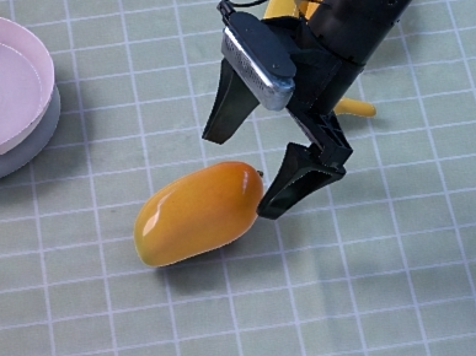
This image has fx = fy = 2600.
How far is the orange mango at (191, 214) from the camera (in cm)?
211.4
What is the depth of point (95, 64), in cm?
225.9
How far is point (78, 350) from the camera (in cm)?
202.1
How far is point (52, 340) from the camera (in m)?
2.029
